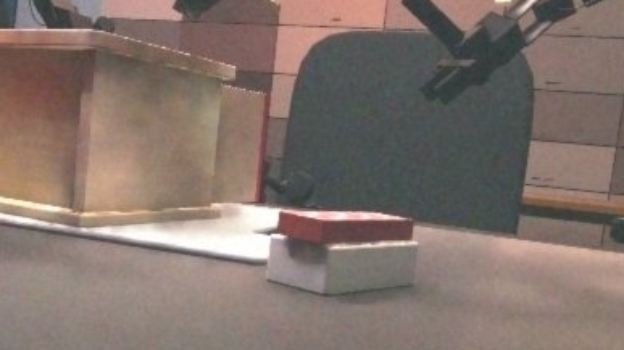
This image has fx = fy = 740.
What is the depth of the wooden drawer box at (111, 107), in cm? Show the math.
Real size: about 10.9 cm
Opposite edges: (89, 227), (124, 37)
Size in pixels = sqrt((124 - 89)^2 + (227 - 37)^2) = 193 px
Depth = focal length * real size / size in pixels = 740 * 10.9 / 193 = 41.8 cm
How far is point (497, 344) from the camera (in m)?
0.26
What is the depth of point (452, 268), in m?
0.44
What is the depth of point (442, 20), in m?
0.83
